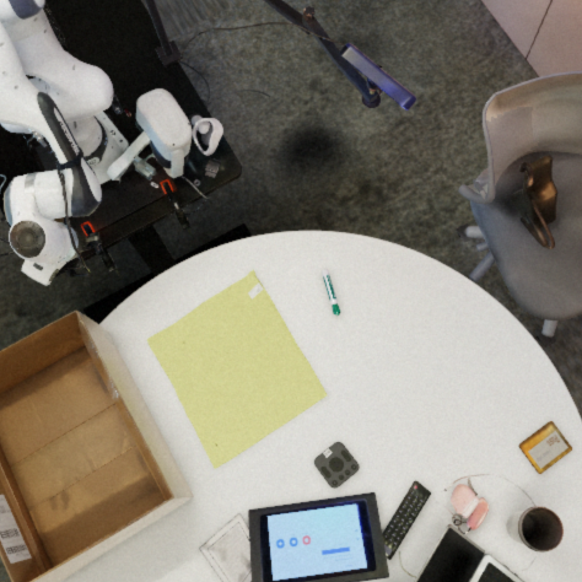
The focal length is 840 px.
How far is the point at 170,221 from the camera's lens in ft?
9.66

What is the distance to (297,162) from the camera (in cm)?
297.5

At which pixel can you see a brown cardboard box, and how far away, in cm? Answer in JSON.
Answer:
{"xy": [59, 484], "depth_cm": 202.1}

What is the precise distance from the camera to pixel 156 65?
2249 millimetres

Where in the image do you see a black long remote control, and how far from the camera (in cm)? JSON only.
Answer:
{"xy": [414, 500], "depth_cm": 195.9}

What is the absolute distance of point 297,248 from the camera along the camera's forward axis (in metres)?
2.14

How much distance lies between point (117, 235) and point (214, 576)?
855mm

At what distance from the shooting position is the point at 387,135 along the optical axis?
9.791 ft

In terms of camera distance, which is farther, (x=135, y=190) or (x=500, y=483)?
(x=135, y=190)

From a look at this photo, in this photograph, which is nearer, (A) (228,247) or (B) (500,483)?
(B) (500,483)

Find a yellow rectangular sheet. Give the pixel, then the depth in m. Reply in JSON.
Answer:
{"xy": [238, 346], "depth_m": 2.082}

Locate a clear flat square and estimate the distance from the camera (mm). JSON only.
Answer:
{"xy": [232, 545], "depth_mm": 1959}

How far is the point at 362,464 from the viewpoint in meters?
2.00

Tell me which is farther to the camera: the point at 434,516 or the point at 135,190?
the point at 135,190

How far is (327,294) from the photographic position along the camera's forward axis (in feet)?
6.91

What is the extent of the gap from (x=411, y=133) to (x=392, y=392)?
4.133ft

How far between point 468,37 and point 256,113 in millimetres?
848

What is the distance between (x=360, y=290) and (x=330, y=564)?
0.65 meters

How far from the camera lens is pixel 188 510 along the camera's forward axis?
78.61 inches

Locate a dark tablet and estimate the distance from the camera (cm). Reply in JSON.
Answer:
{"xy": [287, 545], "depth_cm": 190.5}

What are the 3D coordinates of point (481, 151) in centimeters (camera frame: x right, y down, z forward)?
(68.2, -49.8, 295.1)

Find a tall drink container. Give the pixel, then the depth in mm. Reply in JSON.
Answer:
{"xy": [544, 528], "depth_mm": 1870}

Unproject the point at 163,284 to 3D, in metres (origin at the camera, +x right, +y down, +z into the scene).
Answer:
(-0.324, -0.018, 2.135)
